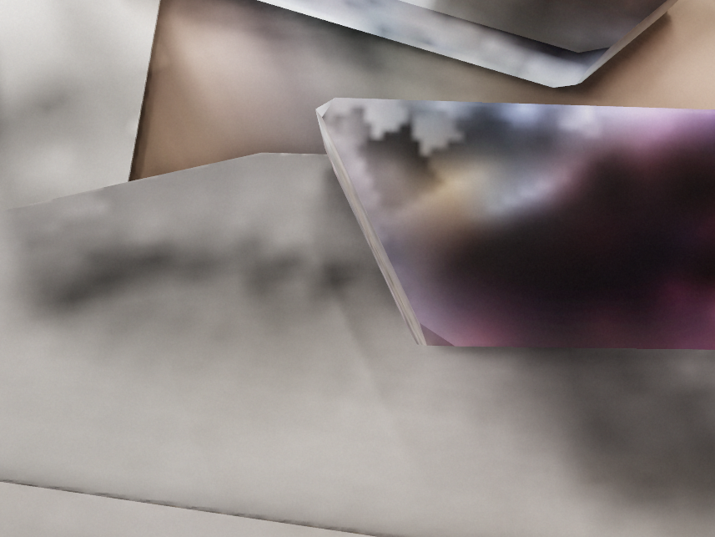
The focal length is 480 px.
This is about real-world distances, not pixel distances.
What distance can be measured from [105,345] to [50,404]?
0.02 meters

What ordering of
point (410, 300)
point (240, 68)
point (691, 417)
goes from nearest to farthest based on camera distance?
point (410, 300), point (691, 417), point (240, 68)

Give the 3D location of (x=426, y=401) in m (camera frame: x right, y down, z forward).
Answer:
(0.019, 0.036, 0.127)

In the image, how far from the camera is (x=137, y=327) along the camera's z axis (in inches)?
5.18

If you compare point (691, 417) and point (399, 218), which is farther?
point (691, 417)

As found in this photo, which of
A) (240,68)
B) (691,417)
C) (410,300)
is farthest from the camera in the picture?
(240,68)

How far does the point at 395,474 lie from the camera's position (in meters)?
0.12

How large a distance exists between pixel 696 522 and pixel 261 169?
149 millimetres

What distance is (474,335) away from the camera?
0.312ft

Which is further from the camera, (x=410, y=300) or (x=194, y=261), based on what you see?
(x=194, y=261)

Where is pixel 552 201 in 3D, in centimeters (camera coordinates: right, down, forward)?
(4.1, -1.4, 9.9)

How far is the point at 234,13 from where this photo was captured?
0.15 metres

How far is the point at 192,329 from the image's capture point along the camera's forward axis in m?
0.13

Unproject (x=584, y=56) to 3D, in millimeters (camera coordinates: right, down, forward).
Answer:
(60, -56, 124)

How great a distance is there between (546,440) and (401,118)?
91mm

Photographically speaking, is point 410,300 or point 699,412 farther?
point 699,412

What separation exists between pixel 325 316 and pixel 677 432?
0.323 feet

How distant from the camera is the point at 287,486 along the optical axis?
0.12 metres

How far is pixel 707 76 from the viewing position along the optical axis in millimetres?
140

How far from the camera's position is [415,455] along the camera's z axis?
12.5 cm

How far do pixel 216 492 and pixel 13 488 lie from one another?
0.05 m

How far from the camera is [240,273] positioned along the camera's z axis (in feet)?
0.44

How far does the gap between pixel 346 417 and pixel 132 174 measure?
94mm
